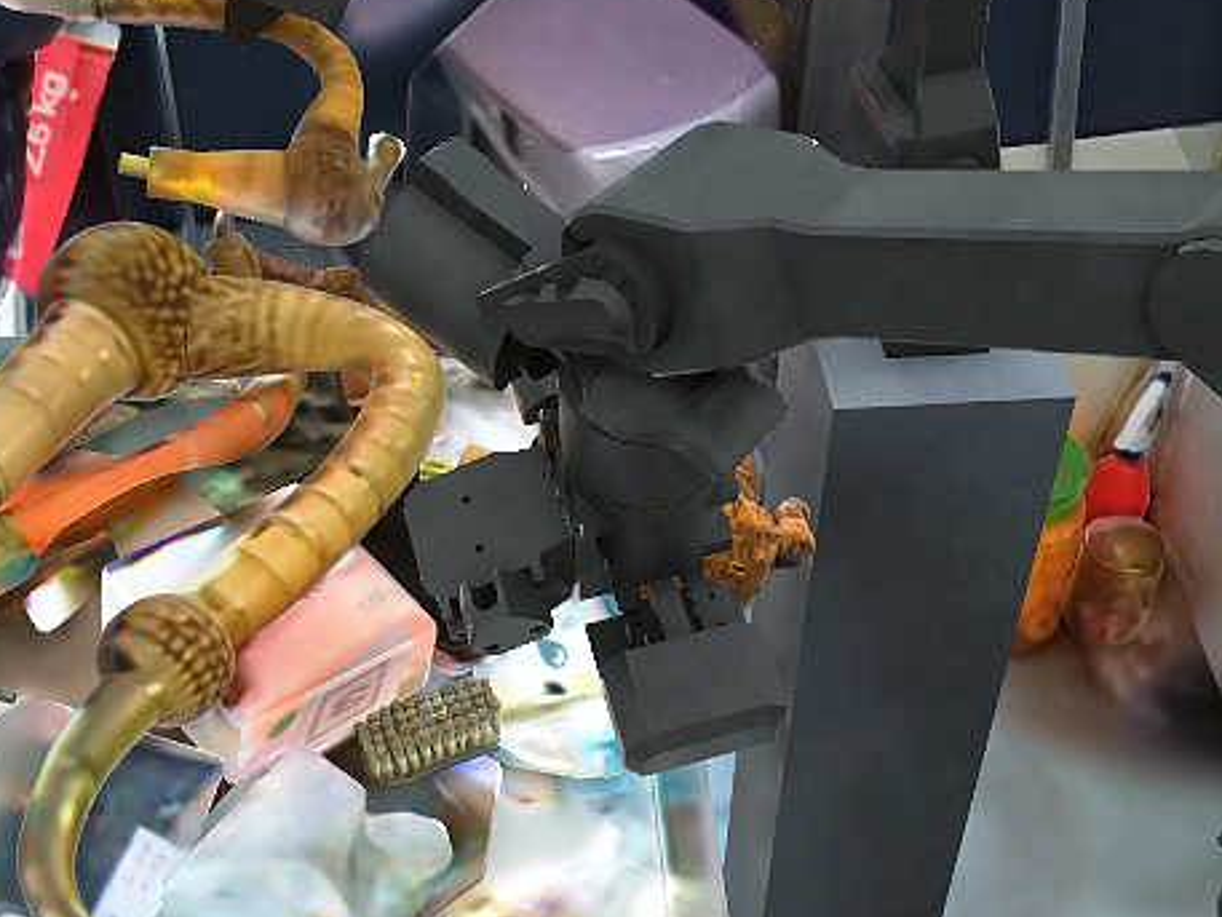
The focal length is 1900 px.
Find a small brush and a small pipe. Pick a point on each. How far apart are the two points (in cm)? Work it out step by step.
Small brush: at (479, 725), depth ≈ 85.1 cm
Small pipe: at (338, 185), depth ≈ 82.3 cm
Offset in the image plane ≈ 24.4 cm
Depth offset = 85.1 - 82.3 = 2.8 cm
Straight-line distance = √(offset in the image plane² + depth offset²) = √(24.4² + 2.8²) = 24.6 cm
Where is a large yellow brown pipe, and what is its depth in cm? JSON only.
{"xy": [105, 343], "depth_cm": 92.7}
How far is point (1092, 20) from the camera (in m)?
1.549
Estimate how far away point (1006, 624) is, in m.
1.203
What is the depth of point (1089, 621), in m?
1.814
